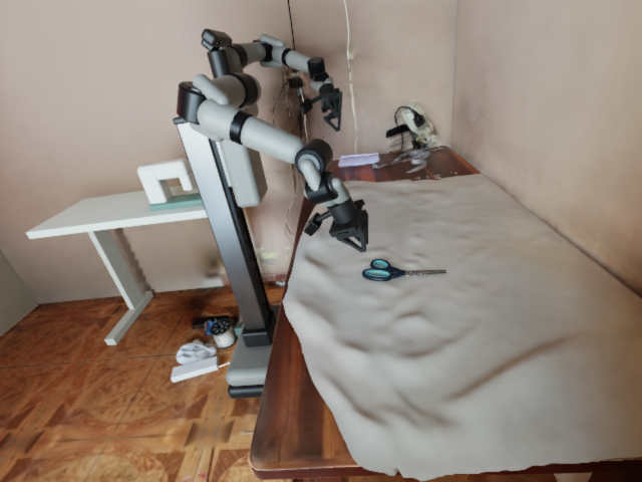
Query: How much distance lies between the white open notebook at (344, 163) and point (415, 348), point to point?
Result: Close to 1239 mm.
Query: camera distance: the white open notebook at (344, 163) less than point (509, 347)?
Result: nope
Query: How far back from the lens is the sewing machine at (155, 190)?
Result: 1632 mm, roughly.
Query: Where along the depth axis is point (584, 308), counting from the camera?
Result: Around 657 mm.
